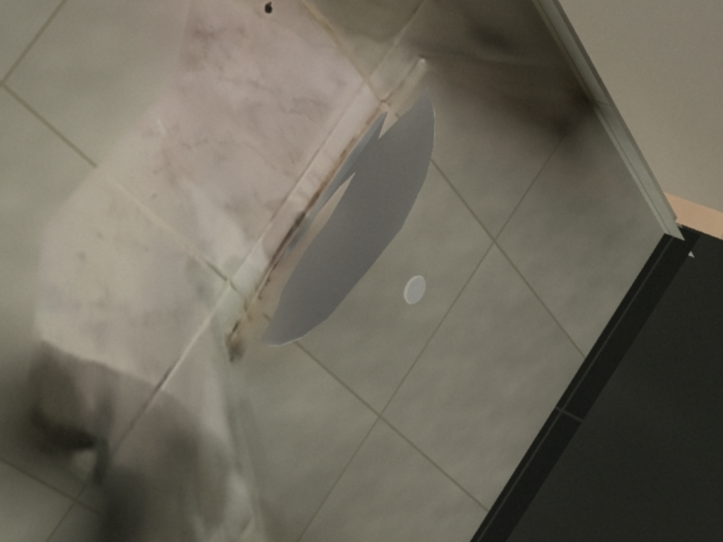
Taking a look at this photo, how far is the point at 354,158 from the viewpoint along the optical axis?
164.9 cm

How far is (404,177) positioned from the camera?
1.728 m

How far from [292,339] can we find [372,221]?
0.621ft

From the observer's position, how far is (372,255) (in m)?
1.735

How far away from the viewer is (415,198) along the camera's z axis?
175.4cm

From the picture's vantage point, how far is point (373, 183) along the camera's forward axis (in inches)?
66.47

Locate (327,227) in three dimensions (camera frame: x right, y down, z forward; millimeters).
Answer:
(-43, -55, 1657)

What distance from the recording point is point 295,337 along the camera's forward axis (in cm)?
168.3

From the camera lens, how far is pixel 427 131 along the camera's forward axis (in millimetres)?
1732

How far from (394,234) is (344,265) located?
91mm

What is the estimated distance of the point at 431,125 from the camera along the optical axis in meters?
1.734

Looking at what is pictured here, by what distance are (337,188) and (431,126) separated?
0.176m

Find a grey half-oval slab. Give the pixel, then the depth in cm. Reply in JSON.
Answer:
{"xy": [387, 210], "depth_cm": 172.5}

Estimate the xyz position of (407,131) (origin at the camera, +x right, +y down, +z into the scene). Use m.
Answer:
(0.061, -0.184, 1.705)

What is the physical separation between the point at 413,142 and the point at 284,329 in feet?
0.994
